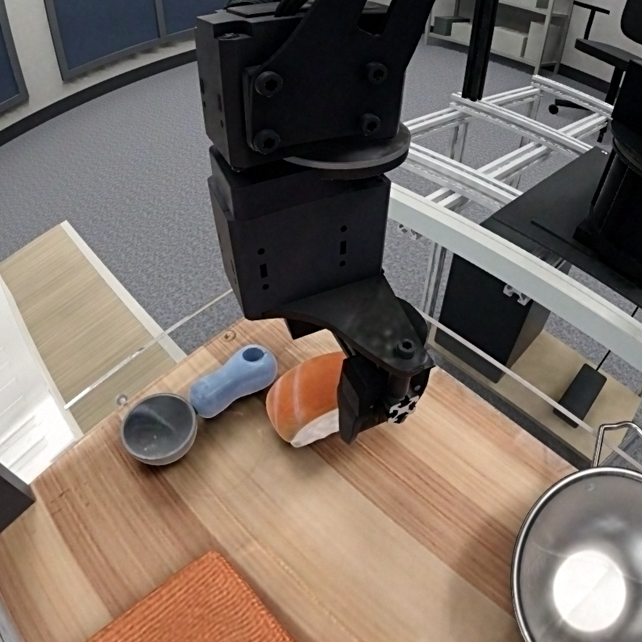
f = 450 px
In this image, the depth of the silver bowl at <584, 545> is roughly 154 mm.
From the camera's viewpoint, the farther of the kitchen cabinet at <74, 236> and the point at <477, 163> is the point at <477, 163>.
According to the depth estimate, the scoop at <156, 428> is 205 mm from the camera.
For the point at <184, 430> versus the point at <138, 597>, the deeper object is the point at <184, 430>.
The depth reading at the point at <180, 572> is 151 mm.
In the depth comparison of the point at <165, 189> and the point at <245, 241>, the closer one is the point at <245, 241>.
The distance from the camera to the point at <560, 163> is 1699 mm.
